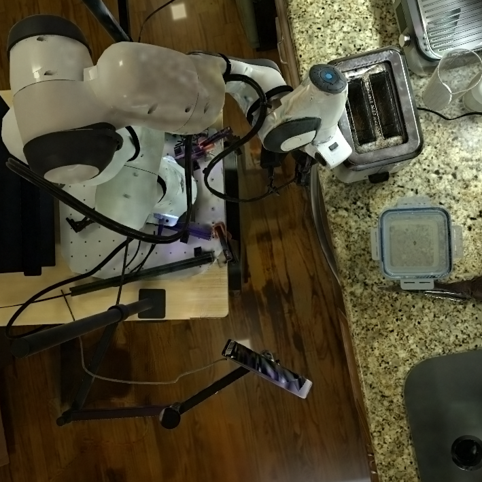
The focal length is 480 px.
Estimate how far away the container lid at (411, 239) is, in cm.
114.3
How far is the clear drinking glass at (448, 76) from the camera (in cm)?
108.9
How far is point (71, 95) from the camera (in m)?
0.580
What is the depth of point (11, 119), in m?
0.665
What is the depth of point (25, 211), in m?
1.193
